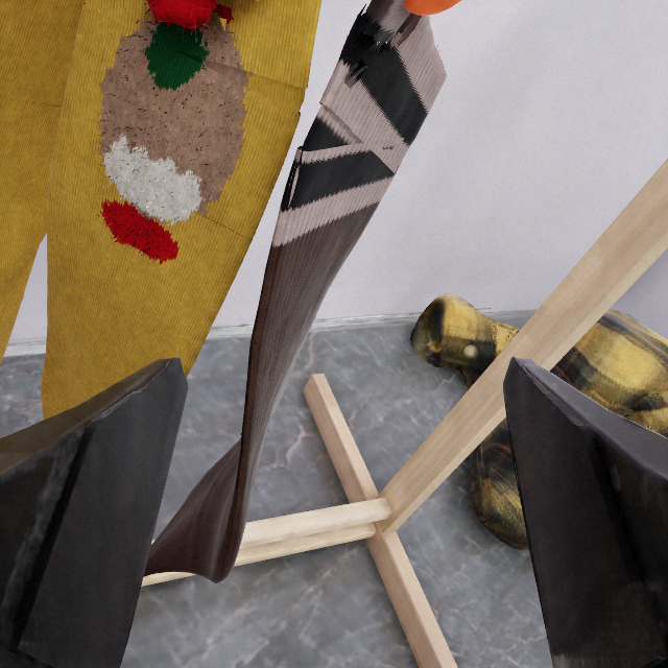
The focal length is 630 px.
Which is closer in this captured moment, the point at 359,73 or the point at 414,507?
the point at 359,73

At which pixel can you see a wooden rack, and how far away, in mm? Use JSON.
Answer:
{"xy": [460, 435], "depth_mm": 383}

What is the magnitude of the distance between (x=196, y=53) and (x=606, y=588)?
15.6cm

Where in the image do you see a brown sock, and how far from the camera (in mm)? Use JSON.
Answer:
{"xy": [314, 224], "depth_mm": 159}

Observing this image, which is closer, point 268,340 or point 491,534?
point 268,340

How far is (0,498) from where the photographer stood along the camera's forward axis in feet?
0.27

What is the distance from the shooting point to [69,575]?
9.8cm

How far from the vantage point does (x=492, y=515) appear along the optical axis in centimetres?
50.4

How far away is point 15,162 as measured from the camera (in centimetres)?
23.1

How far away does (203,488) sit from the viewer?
0.917 feet

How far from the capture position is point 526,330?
13.37 inches

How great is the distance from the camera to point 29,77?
0.686 feet

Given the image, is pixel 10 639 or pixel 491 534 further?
pixel 491 534

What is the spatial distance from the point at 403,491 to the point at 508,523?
0.12 m

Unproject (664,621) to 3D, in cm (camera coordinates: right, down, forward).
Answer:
(4.2, 3.7, 8.1)

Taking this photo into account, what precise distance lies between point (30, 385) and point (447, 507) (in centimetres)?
33.5

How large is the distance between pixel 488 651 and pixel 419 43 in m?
0.43

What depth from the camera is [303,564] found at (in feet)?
1.43

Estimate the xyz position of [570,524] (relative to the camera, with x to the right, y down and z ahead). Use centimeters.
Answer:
(4.1, 3.3, 10.9)
